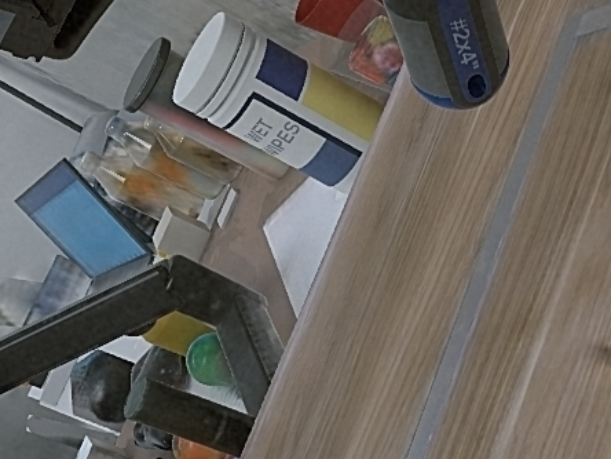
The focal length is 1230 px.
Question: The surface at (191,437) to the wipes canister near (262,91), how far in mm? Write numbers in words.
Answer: Three hundred ninety-four millimetres.

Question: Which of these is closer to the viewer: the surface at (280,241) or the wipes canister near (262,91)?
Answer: The wipes canister near (262,91).

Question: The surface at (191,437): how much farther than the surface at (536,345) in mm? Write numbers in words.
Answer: Three hundred forty-five millimetres.

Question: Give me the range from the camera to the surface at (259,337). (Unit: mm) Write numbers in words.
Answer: One thousand one hundred forty-six millimetres.

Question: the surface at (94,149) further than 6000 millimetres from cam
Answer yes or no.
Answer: No.

